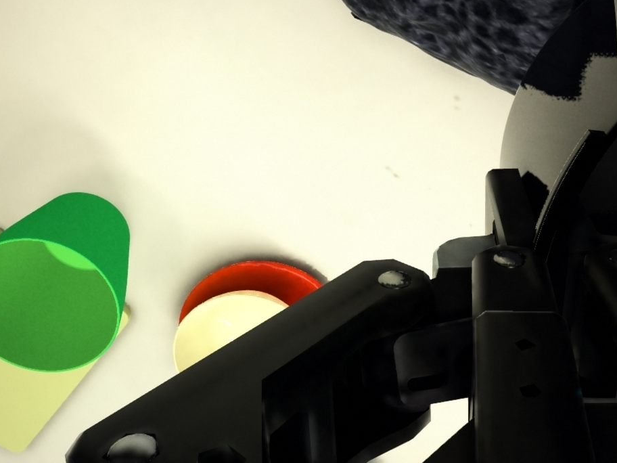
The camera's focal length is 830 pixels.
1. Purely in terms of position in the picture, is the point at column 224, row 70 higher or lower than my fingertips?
higher
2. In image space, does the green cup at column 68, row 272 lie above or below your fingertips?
below
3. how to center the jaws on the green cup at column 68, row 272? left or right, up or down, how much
left by 21.4 cm, then down by 16.3 cm
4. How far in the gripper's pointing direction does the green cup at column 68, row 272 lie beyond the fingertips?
25.1 cm
